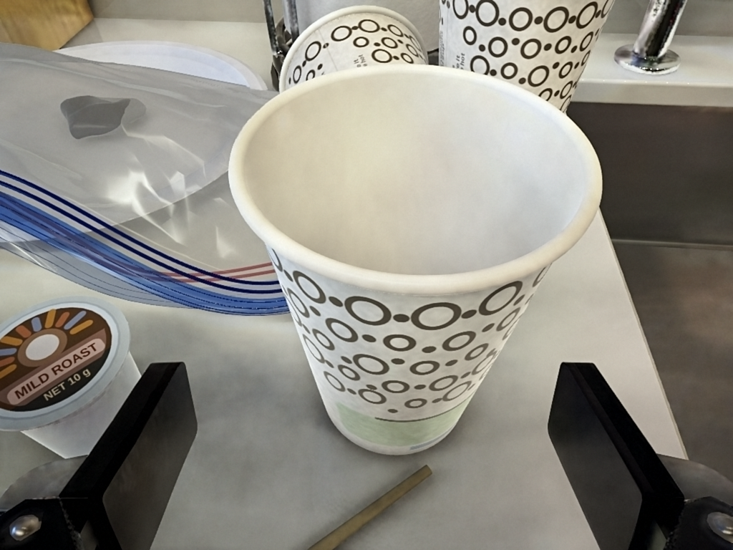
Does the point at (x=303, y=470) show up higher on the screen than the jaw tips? No.
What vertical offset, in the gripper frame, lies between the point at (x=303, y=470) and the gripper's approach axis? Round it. Down 3 in.
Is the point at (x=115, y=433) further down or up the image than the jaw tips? Down.
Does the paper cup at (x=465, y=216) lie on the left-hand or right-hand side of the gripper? Right.
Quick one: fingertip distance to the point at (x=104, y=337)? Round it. Approx. 4 in.
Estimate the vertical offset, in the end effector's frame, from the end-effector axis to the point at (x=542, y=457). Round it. Down 3 in.
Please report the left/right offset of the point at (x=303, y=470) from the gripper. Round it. Left 1 in.
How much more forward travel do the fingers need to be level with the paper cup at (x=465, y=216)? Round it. Approx. 2 in.
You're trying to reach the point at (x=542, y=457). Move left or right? Right.
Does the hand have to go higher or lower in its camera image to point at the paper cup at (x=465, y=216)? Up.
